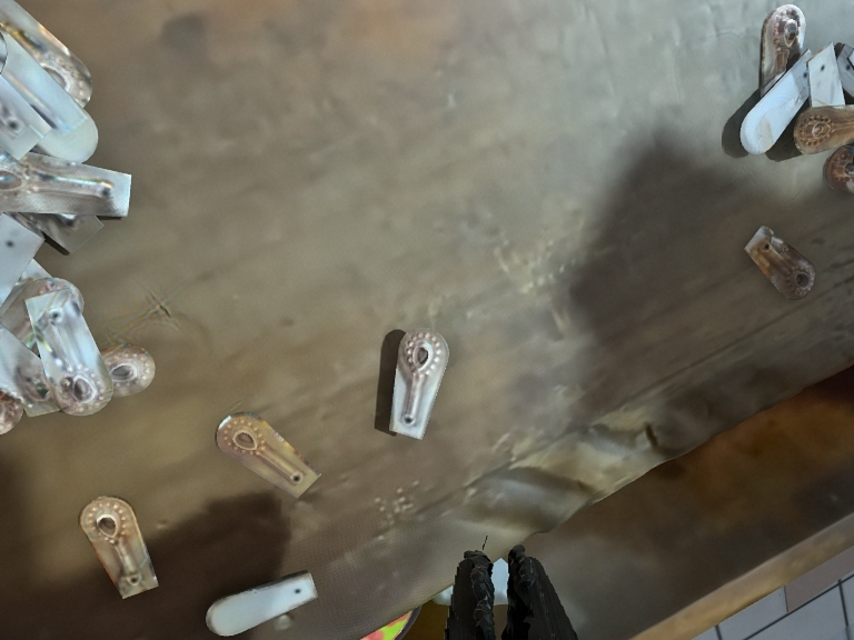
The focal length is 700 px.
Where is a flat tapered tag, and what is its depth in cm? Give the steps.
Position in the image: (247, 607)
Edge pixels: (206, 622), (314, 587)
Span in pixels = sqrt((314 - 206)**2 + (622 - 587)**2) = 114 px
True span ~ 2.8 cm
Depth = focal length * true span / span in pixels = 700 * 2.8 / 114 = 17.2 cm
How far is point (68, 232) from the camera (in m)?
0.14
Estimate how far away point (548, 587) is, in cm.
10.3
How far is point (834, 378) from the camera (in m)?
0.41
